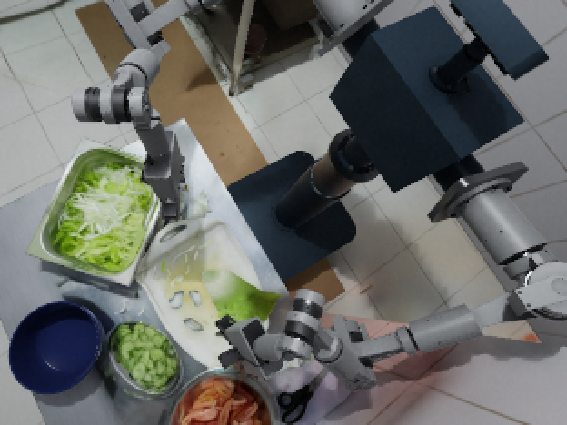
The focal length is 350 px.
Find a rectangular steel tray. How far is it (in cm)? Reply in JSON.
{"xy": [95, 155], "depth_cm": 95.1}
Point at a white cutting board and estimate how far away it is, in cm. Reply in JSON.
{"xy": [238, 262], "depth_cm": 98.5}
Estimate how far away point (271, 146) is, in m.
2.078
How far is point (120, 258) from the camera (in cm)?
91.0
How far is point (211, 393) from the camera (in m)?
0.866
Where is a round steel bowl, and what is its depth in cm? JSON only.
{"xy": [184, 396], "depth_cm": 84.1}
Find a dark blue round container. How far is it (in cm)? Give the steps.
Location: (37, 349)
Edge pixels: (25, 317), (85, 377)
Apparent size = √((85 - 25)² + (377 - 317)²) = 85 px
Real size ≈ 19.5 cm
Distance from the camera = focal length × real size / apparent size = 350 × 19.5 / 85 = 80.3 cm
